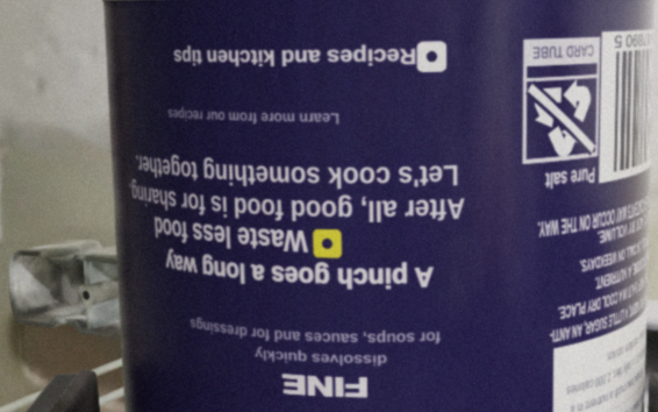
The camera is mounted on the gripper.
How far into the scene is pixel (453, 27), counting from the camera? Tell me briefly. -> About 155 mm.
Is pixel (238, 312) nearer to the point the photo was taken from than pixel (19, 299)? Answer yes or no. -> yes
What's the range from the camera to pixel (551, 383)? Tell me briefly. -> Depth: 167 mm.
